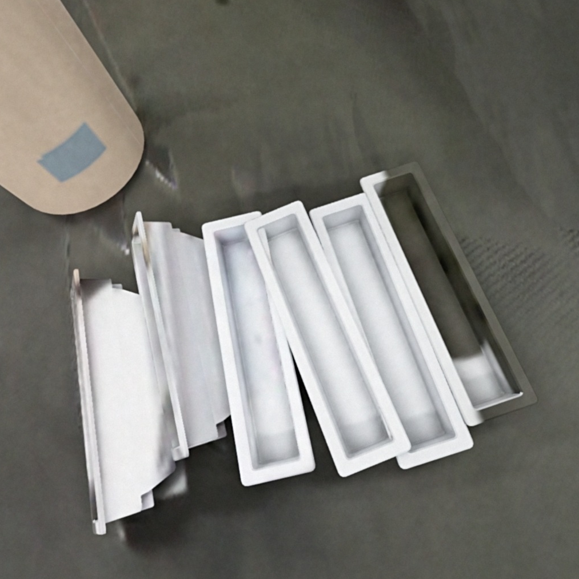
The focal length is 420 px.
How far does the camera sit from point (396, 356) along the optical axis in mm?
213

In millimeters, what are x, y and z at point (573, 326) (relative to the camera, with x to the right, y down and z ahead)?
(158, 20, 229)

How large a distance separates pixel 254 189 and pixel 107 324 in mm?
127

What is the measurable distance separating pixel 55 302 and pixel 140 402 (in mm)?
102

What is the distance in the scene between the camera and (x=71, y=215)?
11.63 inches

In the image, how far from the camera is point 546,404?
0.218 m

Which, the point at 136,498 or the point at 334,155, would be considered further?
the point at 334,155

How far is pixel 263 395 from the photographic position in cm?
21.6

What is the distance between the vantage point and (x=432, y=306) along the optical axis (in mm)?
218

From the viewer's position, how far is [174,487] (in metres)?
0.229

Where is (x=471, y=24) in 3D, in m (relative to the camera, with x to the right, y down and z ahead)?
(0.135, -0.196, 0.305)

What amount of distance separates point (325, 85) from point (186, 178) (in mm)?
122

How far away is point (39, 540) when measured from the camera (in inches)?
9.01

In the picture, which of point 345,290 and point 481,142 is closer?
point 345,290

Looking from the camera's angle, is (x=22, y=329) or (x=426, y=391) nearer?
(x=426, y=391)

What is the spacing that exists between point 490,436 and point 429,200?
12.8 centimetres

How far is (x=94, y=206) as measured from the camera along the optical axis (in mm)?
284
